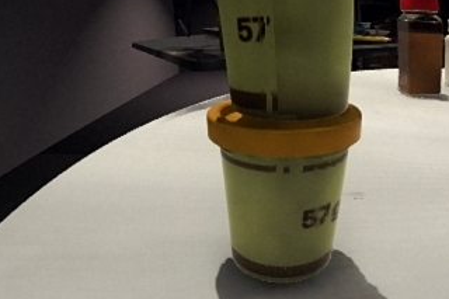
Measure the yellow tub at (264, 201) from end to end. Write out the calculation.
Real span ≈ 3.7 cm
Edges: (227, 214), (339, 214)
Apparent span = 339 − 227 = 112 px
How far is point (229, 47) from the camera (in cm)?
11.1
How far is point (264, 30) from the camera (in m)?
0.098
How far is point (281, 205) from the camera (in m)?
0.112
